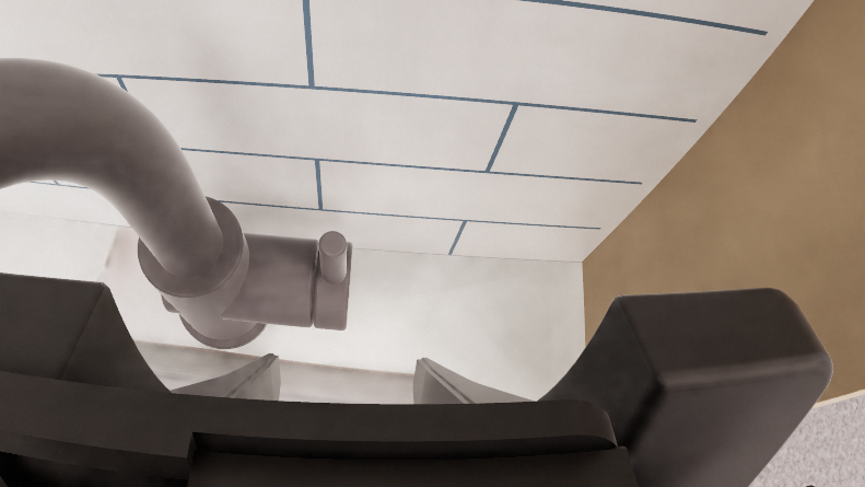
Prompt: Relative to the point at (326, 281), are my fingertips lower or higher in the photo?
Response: lower

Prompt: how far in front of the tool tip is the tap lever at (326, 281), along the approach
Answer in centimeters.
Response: about 3.8 centimeters

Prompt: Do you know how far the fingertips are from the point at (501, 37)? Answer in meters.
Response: about 0.089 meters

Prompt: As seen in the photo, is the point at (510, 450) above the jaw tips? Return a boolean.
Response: false

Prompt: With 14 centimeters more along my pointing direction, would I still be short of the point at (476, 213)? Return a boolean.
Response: false

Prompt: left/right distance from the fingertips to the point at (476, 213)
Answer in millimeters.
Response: right 42 millimeters

